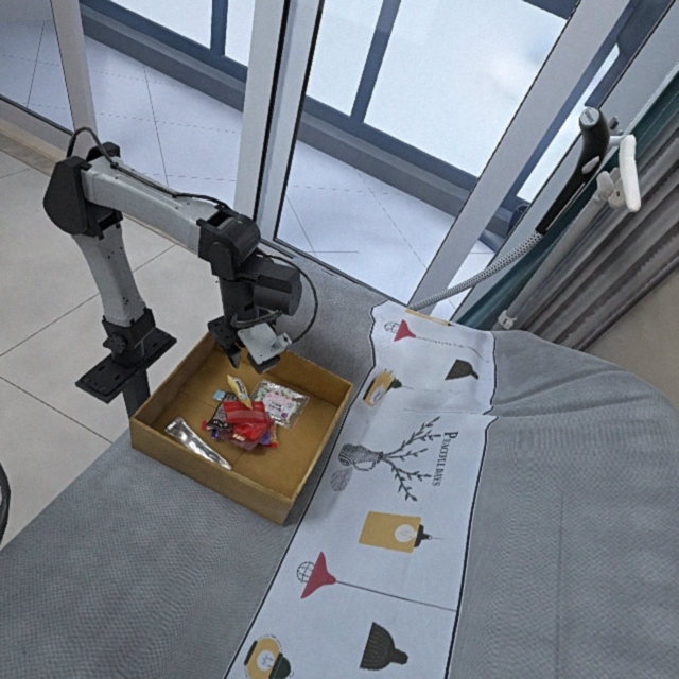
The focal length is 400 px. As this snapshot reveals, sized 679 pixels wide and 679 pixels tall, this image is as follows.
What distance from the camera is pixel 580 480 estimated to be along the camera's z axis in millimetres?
554

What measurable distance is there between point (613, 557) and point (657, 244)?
0.800m

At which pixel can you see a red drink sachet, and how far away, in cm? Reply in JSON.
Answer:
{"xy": [241, 437], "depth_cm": 74.7}

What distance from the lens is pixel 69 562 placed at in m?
0.617

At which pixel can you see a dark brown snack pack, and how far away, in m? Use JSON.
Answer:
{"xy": [221, 423], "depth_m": 0.757}

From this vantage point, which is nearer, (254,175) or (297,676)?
(297,676)

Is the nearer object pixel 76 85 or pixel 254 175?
pixel 254 175

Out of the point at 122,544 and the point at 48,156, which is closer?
the point at 122,544

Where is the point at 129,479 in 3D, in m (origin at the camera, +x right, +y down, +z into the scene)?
(-0.378, 0.252, 0.718)

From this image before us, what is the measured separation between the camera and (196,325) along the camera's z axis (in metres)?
1.425

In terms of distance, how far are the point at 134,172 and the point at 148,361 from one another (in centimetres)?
45.2

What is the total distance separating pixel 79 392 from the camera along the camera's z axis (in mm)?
1144

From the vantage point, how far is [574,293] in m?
1.093

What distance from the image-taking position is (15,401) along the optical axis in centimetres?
107.8

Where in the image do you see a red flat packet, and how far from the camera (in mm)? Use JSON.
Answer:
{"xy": [240, 413], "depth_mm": 780}

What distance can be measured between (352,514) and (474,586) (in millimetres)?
248

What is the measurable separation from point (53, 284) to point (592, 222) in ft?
5.347

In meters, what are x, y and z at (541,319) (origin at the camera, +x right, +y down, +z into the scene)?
(0.575, -0.056, 1.130)

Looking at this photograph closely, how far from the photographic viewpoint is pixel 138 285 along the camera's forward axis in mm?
1468

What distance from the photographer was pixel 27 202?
159.0 centimetres

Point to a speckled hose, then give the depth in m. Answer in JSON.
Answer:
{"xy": [464, 285], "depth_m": 1.122}
